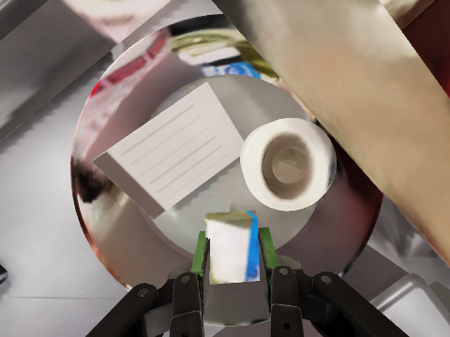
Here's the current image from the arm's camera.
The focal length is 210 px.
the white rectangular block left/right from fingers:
30 mm to the left.
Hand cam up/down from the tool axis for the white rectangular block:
Up.
